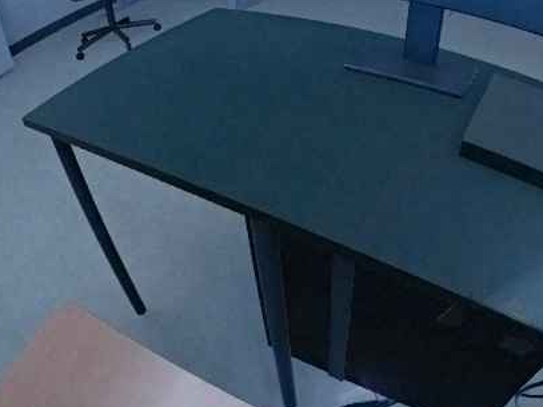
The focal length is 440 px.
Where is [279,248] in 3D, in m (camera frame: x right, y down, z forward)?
(0.010, 0.059, 0.570)

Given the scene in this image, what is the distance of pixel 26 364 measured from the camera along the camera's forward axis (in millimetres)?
259

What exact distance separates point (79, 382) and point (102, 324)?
4.5 centimetres

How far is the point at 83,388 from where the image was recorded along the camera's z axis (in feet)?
0.798

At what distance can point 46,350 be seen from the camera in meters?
0.267

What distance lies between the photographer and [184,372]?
248 millimetres

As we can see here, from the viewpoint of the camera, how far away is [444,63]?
733 millimetres

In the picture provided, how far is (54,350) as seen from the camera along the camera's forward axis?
26.6 cm

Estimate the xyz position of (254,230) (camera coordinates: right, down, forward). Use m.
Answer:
(-0.021, 0.032, 0.533)

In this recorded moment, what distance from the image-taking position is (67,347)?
0.267 meters

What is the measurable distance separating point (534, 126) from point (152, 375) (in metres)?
0.574

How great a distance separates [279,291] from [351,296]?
108 millimetres

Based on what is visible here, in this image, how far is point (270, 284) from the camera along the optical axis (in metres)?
0.596

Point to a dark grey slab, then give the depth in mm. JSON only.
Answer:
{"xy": [507, 115], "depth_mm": 556}
